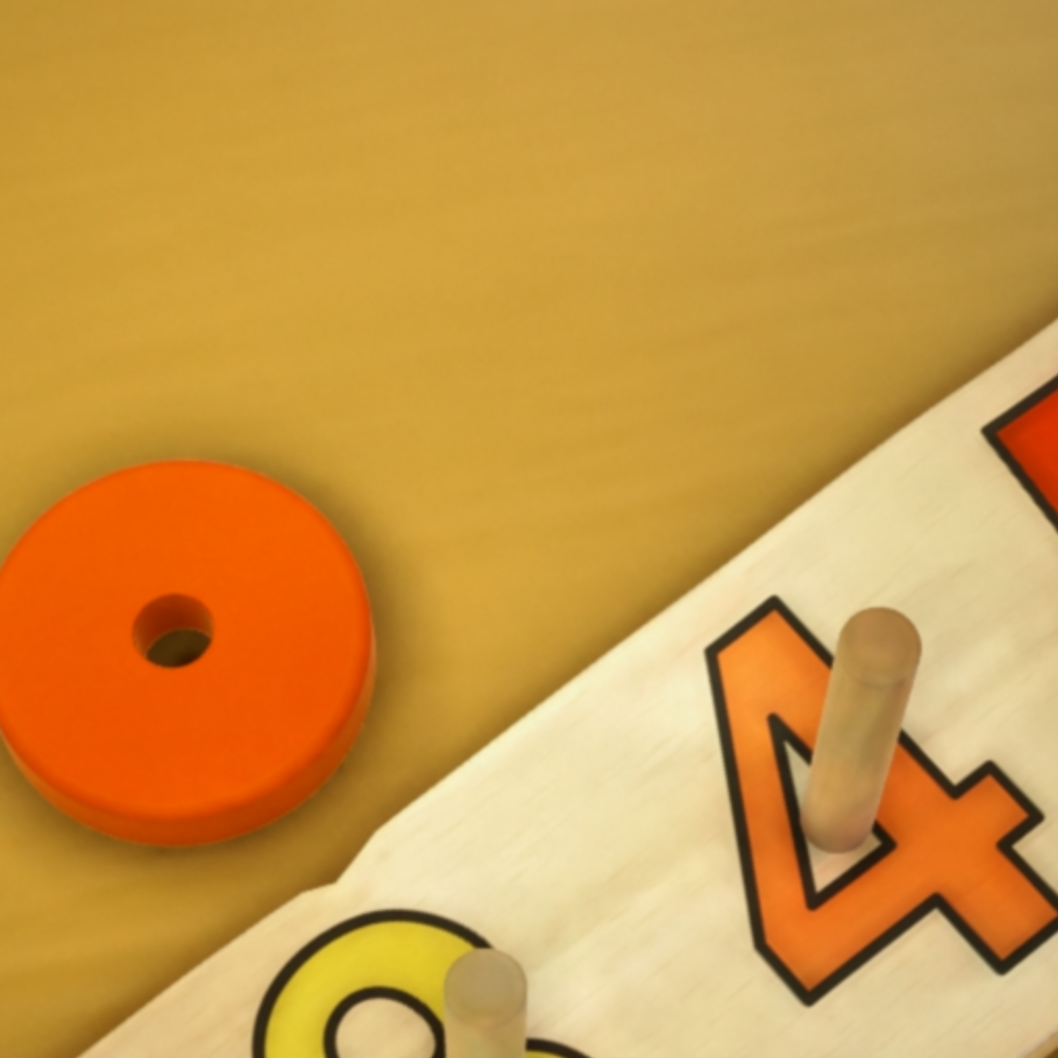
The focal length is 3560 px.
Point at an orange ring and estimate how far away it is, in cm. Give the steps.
Position in the image: (96, 695)
Endpoints: (132, 467), (225, 839)
Apparent size = √((225 - 132)² + (839 - 467)²) = 383 px
Actual size ≈ 3.8 cm
Distance from the camera = focal length · actual size / apparent size = 3560 · 3.8 / 383 = 35.3 cm
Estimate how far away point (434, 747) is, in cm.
34.2
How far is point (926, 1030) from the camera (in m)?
0.315
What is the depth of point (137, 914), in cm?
33.7
